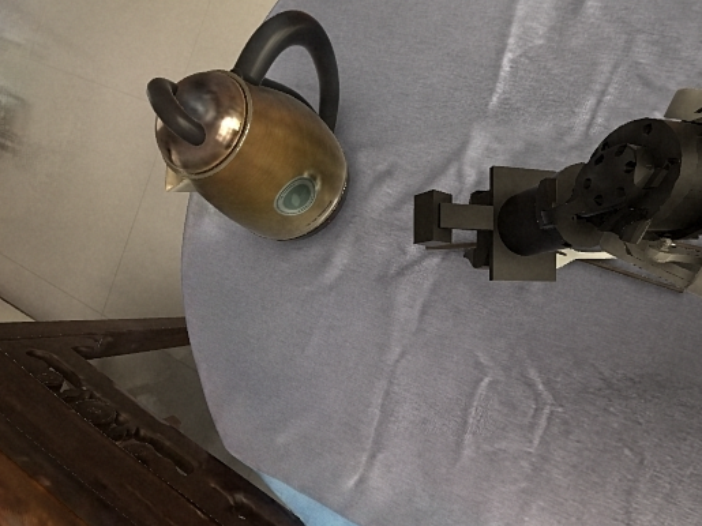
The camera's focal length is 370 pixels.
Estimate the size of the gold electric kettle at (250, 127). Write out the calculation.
True span ≈ 20.2 cm
Opposite edges: (237, 58), (273, 241)
Span in pixels = √((273 − 237)² + (241 − 58)²) = 187 px
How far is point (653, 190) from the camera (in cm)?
19.3
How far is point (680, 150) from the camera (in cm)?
18.0
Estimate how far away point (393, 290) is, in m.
0.474
